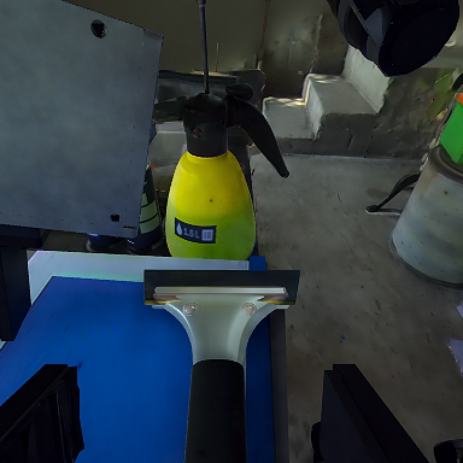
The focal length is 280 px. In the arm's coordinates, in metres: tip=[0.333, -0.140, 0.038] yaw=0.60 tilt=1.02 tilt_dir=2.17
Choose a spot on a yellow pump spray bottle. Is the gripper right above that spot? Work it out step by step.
Yellow pump spray bottle: pixel (209, 222)
Spot straight below the gripper: (207, 442)
Gap right in the image ≈ -0.015 m
Gap up in the image ≈ 0.247 m
Image right, in the arm's axes = (cos(yaw), sin(yaw)) = (cos(0.60), sin(0.60)) = (0.825, 0.565)
Image up, in the arm's axes = (-sin(yaw), cos(yaw)) = (-0.565, 0.825)
Move = gap right × image right + gap up × image up = -0.015 × (0.825, 0.565) + 0.247 × (-0.565, 0.825) = (-0.152, 0.195) m
Target = tip + move = (0.333, -0.140) + (-0.152, 0.195) = (0.181, 0.055) m
Distance to move = √((-0.152)² + 0.195²) = 0.247 m
Lined up (within 0.02 m)? 0.247 ≥ 0.02, so no
